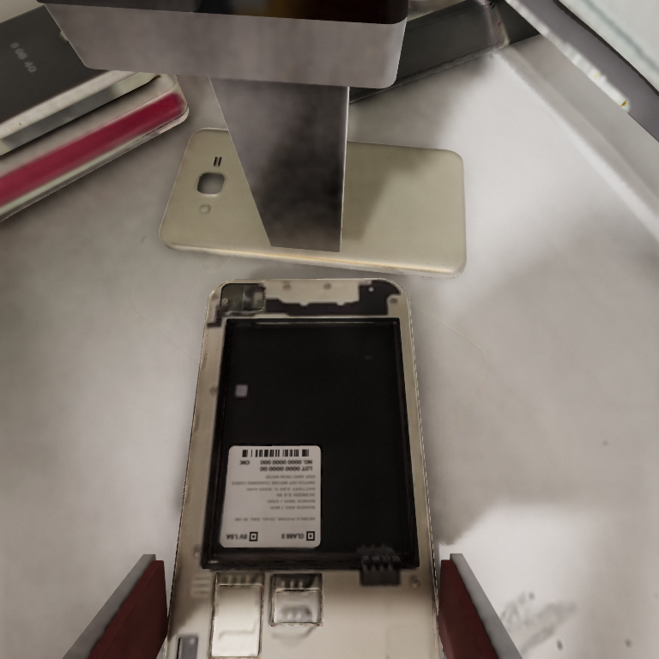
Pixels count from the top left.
How far off is the surface at (261, 422) from whoever took this picture (mm)? Use a full sentence.
Answer:
The surface at (261, 422) sits 110 millimetres from the camera.
Which is the more distant of the surface at (264, 68) and the open phone at (277, 383)? Use a full sentence.
Answer:
In terms of distance to the camera, between the surface at (264, 68) and the open phone at (277, 383) the larger belongs to the open phone at (277, 383).
Which sits in front relative to the camera, the surface at (326, 207) or the surface at (308, 260)? Use a full sentence.
Answer:
Of the surface at (326, 207) and the surface at (308, 260), the one in front from the camera's view is the surface at (326, 207).
I'd like the distance from the camera to the surface at (254, 434). (Unit: mm) Use a full sentence.
Answer:
From the viewpoint of this photo, the surface at (254, 434) is 109 millimetres away.
Along the viewing direction, how far away is the surface at (180, 616) (mm)? Use a full sentence.
Answer:
The range from the camera to the surface at (180, 616) is 89 millimetres.
How far apart, point to point, are the open phone at (277, 383) and the surface at (275, 548) (mm)? Use a full sentence.
Answer:
The direct distance between the open phone at (277, 383) and the surface at (275, 548) works out to 51 millimetres.
